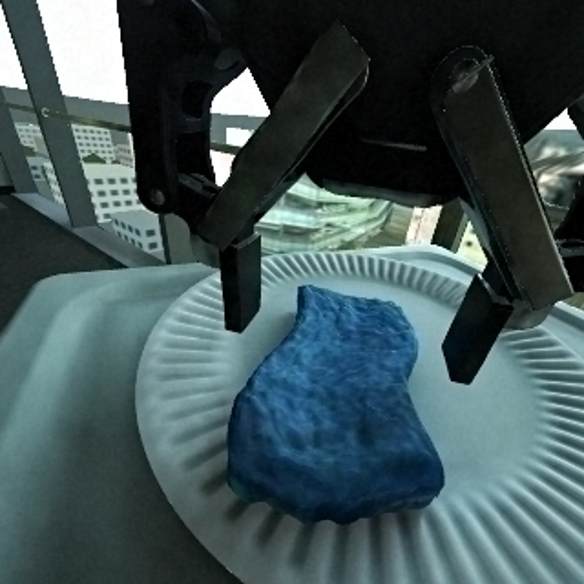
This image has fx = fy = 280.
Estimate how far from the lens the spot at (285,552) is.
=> 68 mm
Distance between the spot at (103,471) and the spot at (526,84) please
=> 155 mm
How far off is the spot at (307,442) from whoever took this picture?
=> 79 mm
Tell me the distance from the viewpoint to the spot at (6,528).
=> 82 mm
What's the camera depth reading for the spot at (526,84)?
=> 55 mm
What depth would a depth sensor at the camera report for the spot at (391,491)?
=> 72 mm
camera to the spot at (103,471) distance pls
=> 95 mm
